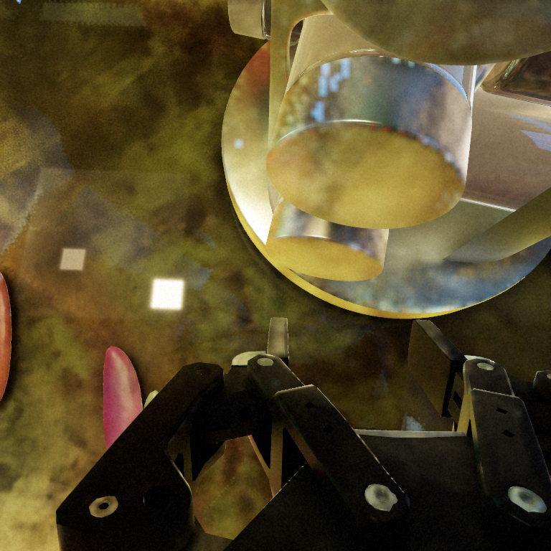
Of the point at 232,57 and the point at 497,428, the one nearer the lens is the point at 497,428.
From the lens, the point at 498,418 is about 89 millimeters away.
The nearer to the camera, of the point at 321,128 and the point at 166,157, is the point at 321,128.
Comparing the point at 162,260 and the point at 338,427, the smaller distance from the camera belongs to the point at 338,427.
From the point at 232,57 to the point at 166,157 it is 80 millimeters.
